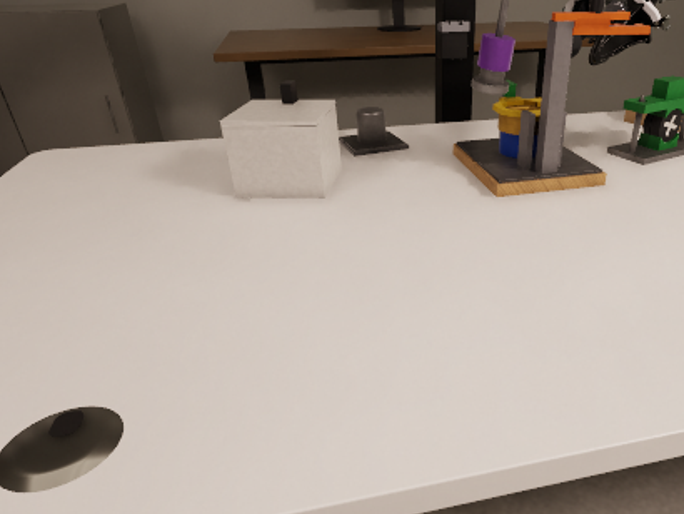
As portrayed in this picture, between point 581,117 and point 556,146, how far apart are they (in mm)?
391

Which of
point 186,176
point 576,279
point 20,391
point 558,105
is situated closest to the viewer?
point 20,391

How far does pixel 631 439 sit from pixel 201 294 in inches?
14.58

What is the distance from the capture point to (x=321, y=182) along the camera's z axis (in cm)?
68.0

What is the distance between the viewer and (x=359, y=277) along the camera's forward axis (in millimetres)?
504

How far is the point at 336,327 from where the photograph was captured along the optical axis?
1.428ft

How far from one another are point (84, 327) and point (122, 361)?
2.68 inches

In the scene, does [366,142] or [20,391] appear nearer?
[20,391]

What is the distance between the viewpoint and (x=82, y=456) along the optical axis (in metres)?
0.339

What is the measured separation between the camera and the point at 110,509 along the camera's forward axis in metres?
0.304

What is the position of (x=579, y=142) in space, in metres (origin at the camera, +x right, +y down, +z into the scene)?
(0.384, -0.184, 0.830)

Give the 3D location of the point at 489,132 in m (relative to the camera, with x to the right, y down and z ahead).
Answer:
(0.257, -0.212, 0.911)

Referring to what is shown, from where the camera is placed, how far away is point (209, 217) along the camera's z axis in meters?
0.662

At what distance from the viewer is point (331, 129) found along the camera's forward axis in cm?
72.2

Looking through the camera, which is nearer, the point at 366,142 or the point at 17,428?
the point at 17,428

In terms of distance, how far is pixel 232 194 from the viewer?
0.726 meters

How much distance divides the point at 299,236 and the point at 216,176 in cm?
25.0
